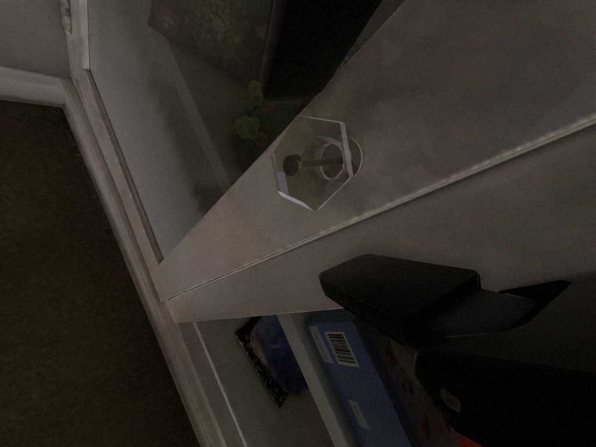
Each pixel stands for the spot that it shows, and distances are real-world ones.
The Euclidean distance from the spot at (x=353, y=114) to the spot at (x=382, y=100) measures 0.5 inches.
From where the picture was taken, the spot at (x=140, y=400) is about 15.3 inches away.
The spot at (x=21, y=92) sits 16.1 inches from the camera.
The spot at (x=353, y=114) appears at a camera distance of 3.3 inches.
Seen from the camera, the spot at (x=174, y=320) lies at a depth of 15.1 inches.
